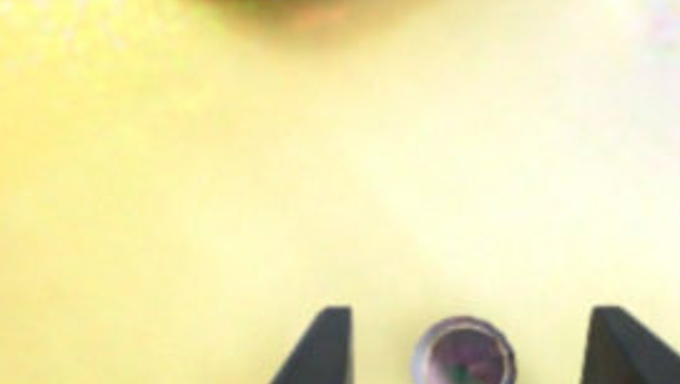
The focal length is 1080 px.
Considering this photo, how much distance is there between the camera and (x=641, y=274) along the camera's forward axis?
0.445 ft

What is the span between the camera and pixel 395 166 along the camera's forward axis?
140 millimetres

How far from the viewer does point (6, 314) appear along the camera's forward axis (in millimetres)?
136

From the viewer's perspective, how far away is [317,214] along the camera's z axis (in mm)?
138

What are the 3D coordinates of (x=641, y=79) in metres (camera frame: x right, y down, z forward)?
(0.040, -0.015, 0.142)

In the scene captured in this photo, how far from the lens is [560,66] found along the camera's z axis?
14.3cm

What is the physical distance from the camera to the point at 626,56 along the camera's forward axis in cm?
14.3

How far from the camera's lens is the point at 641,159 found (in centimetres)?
13.9

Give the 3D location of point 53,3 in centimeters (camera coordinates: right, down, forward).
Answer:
(-3.8, -2.5, 14.6)

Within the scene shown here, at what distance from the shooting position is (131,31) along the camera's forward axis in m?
0.145
